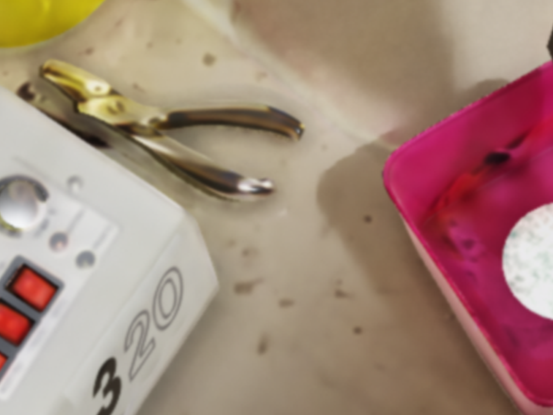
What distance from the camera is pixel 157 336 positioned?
70.1 cm

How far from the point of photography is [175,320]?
709mm

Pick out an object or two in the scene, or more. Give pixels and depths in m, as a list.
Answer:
- round white disc [550, 255]: 0.700 m

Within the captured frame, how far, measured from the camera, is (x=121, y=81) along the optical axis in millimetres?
795

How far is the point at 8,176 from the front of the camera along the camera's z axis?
0.662 m

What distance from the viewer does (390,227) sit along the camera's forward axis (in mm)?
746

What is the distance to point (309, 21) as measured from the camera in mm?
796

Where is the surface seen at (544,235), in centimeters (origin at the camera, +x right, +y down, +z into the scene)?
(11.0, 1.1, 70.5)

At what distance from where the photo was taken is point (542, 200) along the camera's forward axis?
74.0 cm

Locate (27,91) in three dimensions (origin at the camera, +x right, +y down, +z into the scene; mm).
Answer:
(-112, -53, 799)

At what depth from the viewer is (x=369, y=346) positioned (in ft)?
2.376
